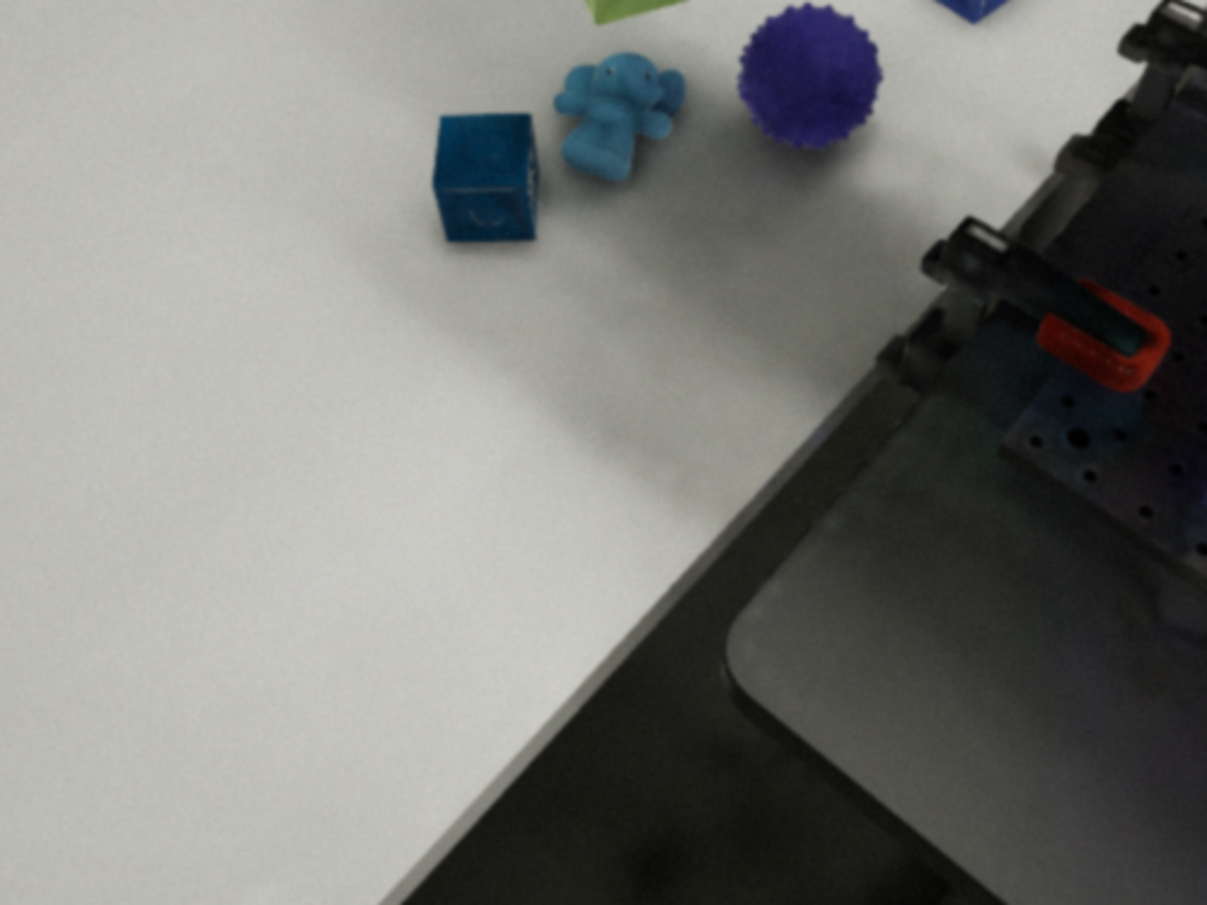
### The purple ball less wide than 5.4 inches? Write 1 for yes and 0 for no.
1

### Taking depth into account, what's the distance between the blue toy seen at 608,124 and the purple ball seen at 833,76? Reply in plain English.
Measured in 3D, the distance from the blue toy seen at 608,124 to the purple ball seen at 833,76 is 5.5 inches.

